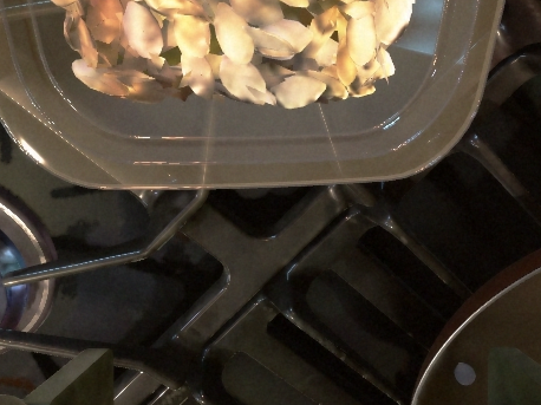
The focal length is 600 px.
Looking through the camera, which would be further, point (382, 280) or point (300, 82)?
point (382, 280)

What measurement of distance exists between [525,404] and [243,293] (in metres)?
0.198

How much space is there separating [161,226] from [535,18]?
0.578 ft

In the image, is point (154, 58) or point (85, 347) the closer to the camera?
point (154, 58)

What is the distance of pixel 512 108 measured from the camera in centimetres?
31.1

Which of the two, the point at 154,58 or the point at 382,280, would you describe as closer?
the point at 154,58

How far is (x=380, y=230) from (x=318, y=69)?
5.51 inches

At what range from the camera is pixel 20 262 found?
0.955 feet

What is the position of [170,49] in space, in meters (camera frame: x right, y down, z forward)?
(-0.032, -0.049, 0.195)

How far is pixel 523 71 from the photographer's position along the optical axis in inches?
10.78

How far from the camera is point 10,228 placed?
0.294 metres

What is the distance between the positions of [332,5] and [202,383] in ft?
0.624

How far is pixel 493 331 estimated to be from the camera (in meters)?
0.291

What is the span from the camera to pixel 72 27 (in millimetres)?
183

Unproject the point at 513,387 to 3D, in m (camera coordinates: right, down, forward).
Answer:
(0.049, 0.038, 0.118)

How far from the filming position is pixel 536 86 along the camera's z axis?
0.309 metres

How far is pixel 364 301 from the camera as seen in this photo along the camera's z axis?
34.5 cm
